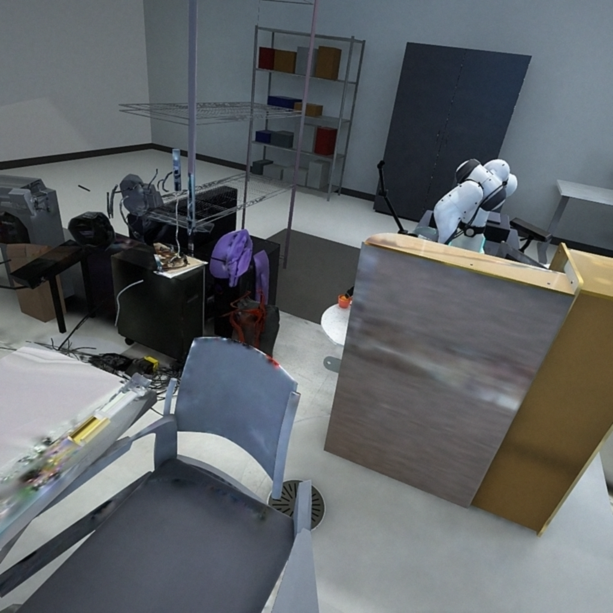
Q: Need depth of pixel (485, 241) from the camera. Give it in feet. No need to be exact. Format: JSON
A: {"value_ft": 8}
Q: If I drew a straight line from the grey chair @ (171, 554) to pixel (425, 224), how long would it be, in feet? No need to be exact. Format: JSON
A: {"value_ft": 7}
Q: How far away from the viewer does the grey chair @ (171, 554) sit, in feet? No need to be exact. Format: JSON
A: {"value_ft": 3}
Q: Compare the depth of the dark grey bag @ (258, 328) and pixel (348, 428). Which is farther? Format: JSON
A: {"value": "dark grey bag @ (258, 328)"}
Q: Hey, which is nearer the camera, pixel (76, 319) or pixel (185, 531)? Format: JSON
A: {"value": "pixel (185, 531)"}
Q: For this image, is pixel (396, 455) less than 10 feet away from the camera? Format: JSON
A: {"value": true}
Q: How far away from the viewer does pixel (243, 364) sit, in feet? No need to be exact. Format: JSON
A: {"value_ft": 3}
